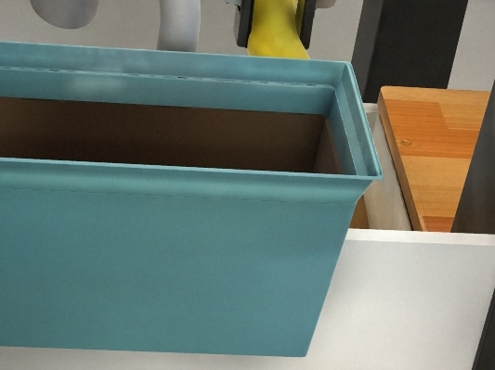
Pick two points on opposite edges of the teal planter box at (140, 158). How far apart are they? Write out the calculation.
Actual span ≈ 14.5 cm
Edge pixels: (134, 351), (145, 49)
Apparent span = √((145 - 134)² + (351 - 49)²) = 302 px
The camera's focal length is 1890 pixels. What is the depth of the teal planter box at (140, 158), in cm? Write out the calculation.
Depth = focal length × actual span / apparent span = 1890 × 14.5 / 302 = 90.7 cm
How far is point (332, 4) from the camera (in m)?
1.103
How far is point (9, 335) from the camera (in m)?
0.894
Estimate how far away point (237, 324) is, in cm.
90.1
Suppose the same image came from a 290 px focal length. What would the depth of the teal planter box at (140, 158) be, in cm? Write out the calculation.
Depth = focal length × actual span / apparent span = 290 × 14.5 / 302 = 13.9 cm
